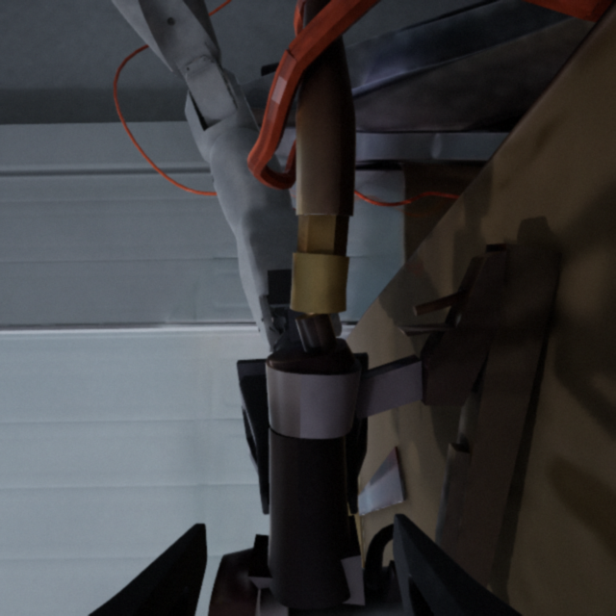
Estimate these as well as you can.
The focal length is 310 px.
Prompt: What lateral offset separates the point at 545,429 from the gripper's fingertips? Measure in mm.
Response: 110 mm to the right

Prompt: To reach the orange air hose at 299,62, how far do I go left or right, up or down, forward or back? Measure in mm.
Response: 0 mm to the left, then 156 mm up, then 41 mm forward

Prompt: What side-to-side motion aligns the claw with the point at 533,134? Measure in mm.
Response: 108 mm to the right

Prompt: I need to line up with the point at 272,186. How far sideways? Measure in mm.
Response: 18 mm to the left

